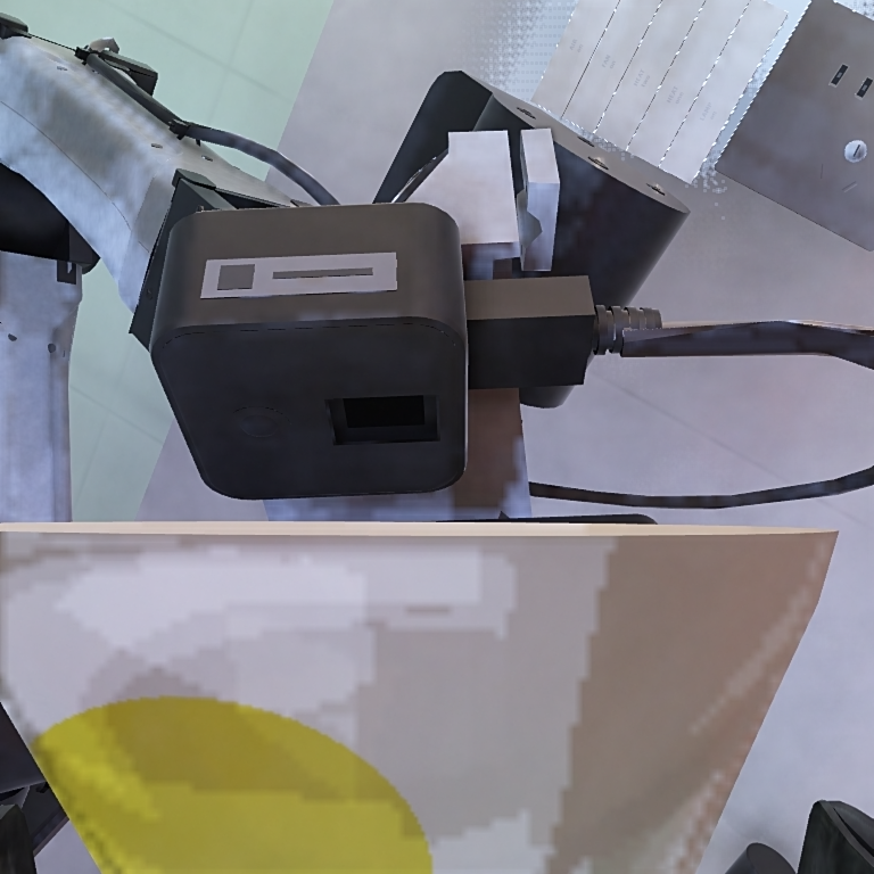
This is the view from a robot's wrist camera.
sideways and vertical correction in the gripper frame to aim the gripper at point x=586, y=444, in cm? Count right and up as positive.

+9.5, -11.1

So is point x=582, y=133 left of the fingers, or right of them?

right

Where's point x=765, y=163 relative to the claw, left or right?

right

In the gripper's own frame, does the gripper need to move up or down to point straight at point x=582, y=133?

up

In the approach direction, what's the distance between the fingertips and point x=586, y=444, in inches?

15.8

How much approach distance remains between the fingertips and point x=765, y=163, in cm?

38.0

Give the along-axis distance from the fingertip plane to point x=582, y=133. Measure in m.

0.419

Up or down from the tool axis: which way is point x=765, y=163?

up

